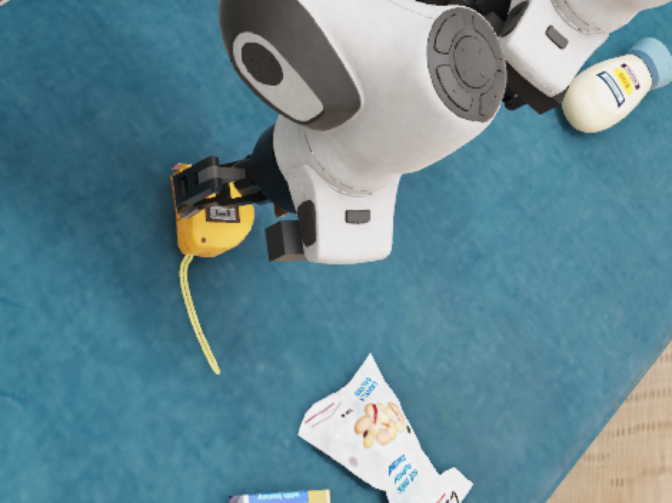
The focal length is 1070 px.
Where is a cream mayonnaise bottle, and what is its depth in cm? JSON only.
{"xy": [588, 96], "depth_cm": 118.0}
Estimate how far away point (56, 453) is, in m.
0.872
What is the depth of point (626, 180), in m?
1.247
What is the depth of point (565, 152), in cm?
120.9
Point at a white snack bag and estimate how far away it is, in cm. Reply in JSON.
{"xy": [376, 415], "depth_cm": 98.0}
